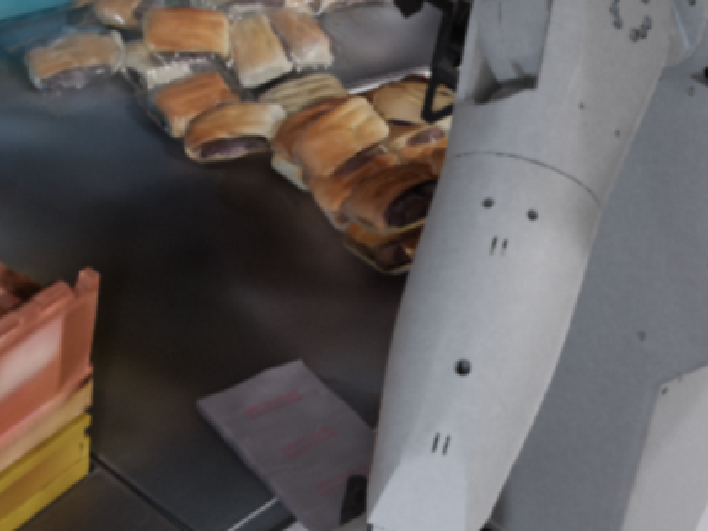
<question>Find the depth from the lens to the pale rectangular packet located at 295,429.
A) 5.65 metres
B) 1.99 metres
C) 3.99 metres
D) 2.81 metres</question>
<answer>B) 1.99 metres</answer>
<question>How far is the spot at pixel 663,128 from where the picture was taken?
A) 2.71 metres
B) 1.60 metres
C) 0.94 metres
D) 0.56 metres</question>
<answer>B) 1.60 metres</answer>
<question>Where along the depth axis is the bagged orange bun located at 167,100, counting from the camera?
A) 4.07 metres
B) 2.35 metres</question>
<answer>B) 2.35 metres</answer>
